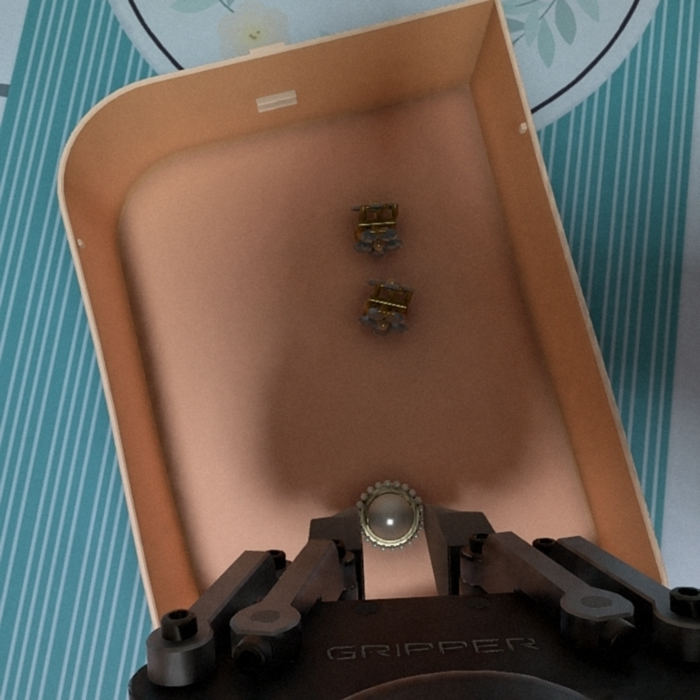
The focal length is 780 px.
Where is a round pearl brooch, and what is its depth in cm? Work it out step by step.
Position in the image: (380, 518)
Endpoints: (385, 481), (396, 546)
Size in the image = √((396 − 385)² + (546 − 481)²) = 66 px
Real size ≈ 2.0 cm
Distance = focal length × real size / size in the image = 780 × 2.0 / 66 = 23.6 cm
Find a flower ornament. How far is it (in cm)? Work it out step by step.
Position in the image: (375, 314)
Endpoints: (380, 335), (392, 278)
Size in the image = √((392 − 380)² + (335 − 278)²) = 58 px
Real size ≈ 1.9 cm
Distance = focal length × real size / size in the image = 780 × 1.9 / 58 = 25.6 cm
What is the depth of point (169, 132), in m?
0.243
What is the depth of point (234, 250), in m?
0.255
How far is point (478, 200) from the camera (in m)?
0.258
